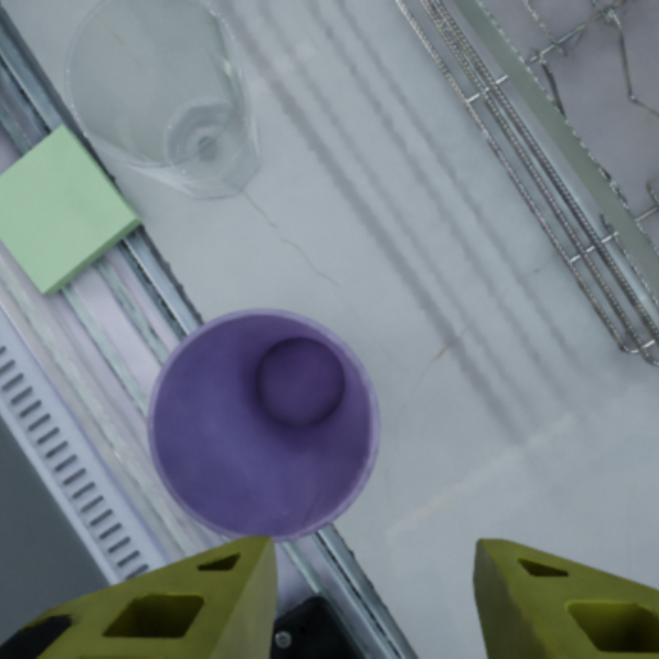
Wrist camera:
Q: lateral offset of the purple cup at (257, 424) from the end effector's fingertips.
(a) right by 59 millimetres
(b) left by 59 millimetres
Answer: b
Determine the left-right offset of the clear cup at (189, 60) from the fingertips.
(a) right by 97 millimetres
(b) left by 97 millimetres
Answer: b
Please say distance from gripper finger tip until the metal wire dish rack at (473, 9).
(a) 198 millimetres
(b) 99 millimetres
Answer: a
Pixel (603, 412) sits on which side of the fingers, left or right?
(a) left
(b) right
Answer: b
what's the side-to-side gap from the fingers to pixel (464, 467)
(a) right by 70 millimetres
(b) left by 70 millimetres
Answer: a
Measured only along the gripper's pointing direction, how far away from the fingertips is the clear cup at (189, 60)?
(a) 53 millimetres
(b) 106 millimetres
(c) 27 millimetres
(d) 212 millimetres
Answer: d
If you want to line up with pixel (522, 466), is it a left or a right move?
(a) left
(b) right
Answer: b
